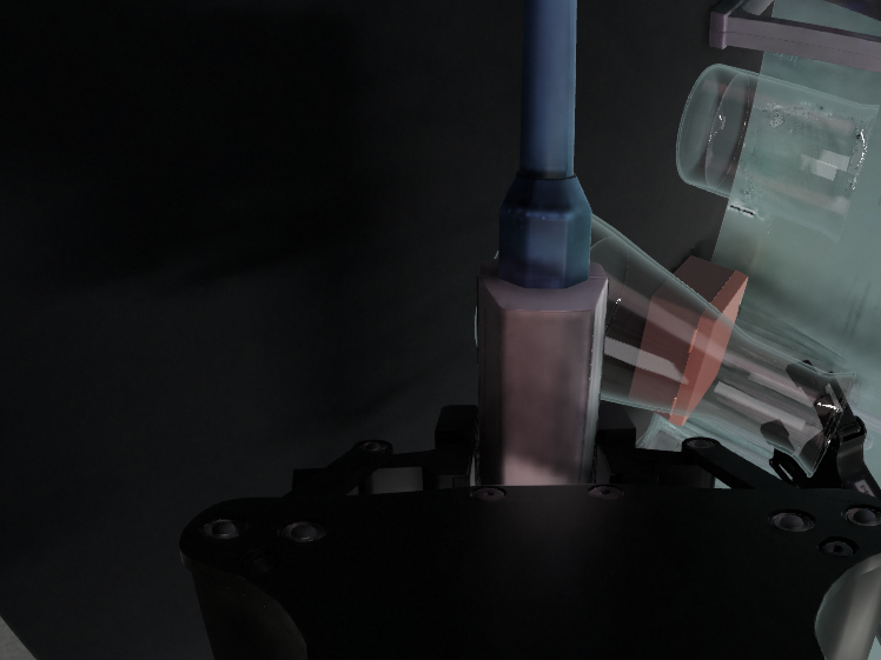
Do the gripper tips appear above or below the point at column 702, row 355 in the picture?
below
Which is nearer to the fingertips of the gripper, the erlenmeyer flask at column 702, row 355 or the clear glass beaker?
the erlenmeyer flask
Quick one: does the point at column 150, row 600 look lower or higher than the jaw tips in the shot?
lower
